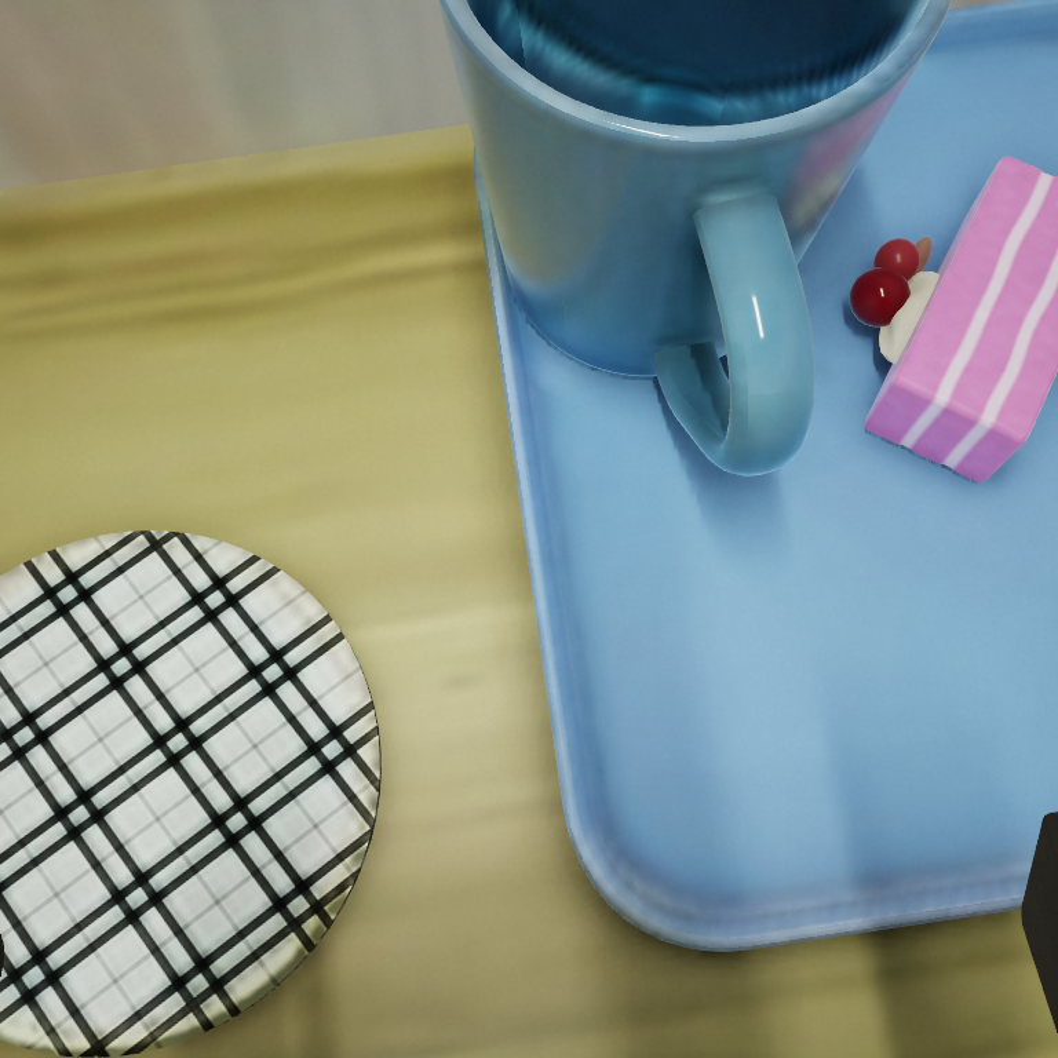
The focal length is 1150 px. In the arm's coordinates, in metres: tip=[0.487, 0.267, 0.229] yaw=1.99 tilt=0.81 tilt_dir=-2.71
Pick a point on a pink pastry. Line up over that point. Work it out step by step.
Pink pastry: pixel (942, 343)
Spot straight below the gripper: (531, 897)
Offset right in the picture ≈ 0.092 m
Offset up in the picture ≈ 0.109 m
Picture right, in the arm's axes = (cos(yaw), sin(yaw)) = (cos(1.99), sin(1.99)) = (-0.407, 0.913)
Picture up, in the arm's axes = (-sin(yaw), cos(yaw)) = (-0.913, -0.407)
Move = offset right × picture right + offset up × picture up = 0.092 × (-0.407, 0.913) + 0.109 × (-0.913, -0.407) = (-0.137, 0.040) m
Goal = tip + move = (0.487, 0.267) + (-0.137, 0.040) = (0.350, 0.307) m
Length of the move = √((-0.137)² + 0.040²) = 0.143 m
Lined up before moving (within 0.02 m)? 0.143 ≥ 0.02, so no
